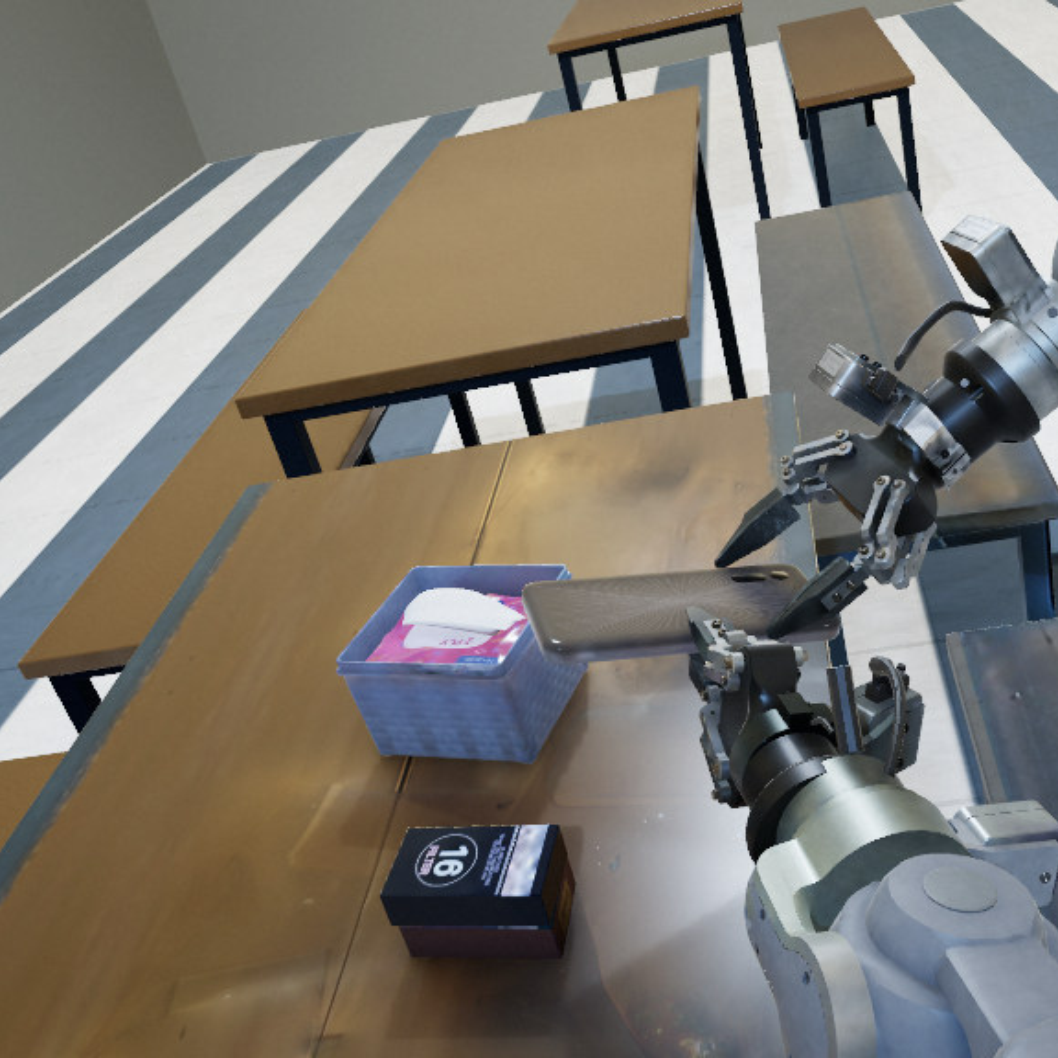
The maximum extent of the cigarette pack at (417, 893) is roughly 10 cm.
The cigarette pack at (417, 893) is roughly 6 cm across.
The cigarette pack at (417, 893) has a depth from the camera of 71 cm.
